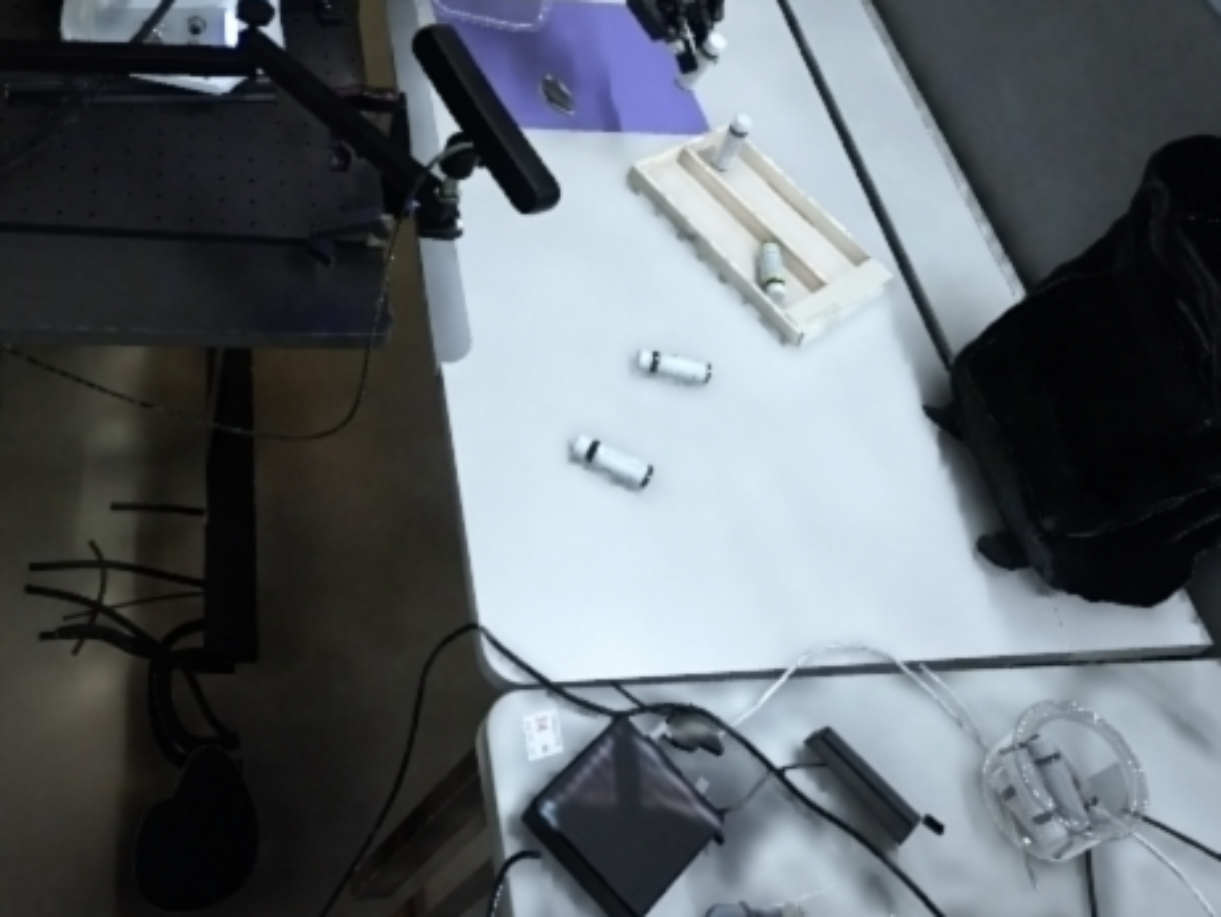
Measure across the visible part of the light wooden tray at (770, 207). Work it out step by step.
Real size ≈ 29.5 cm
Edges: (676, 145), (848, 317)
Size in the image = √((848 - 676)² + (317 - 145)²) = 243 px
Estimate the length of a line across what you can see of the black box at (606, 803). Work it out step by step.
Real size ≈ 11.2 cm
Edges: (569, 763), (676, 877)
Size in the image = √((676 - 569)² + (877 - 763)²) = 156 px
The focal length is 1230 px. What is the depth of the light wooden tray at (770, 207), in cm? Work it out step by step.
Depth = focal length × real size / size in the image = 1230 × 29.5 / 243 = 149.3 cm
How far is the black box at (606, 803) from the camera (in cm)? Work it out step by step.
Depth = focal length × real size / size in the image = 1230 × 11.2 / 156 = 88.3 cm
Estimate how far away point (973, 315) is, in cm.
148.7
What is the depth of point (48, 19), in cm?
130.6
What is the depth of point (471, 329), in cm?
124.8
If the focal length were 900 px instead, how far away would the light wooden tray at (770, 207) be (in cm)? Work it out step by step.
Depth = focal length × real size / size in the image = 900 × 29.5 / 243 = 109.3 cm
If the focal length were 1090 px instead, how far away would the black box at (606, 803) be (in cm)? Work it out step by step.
Depth = focal length × real size / size in the image = 1090 × 11.2 / 156 = 78.3 cm
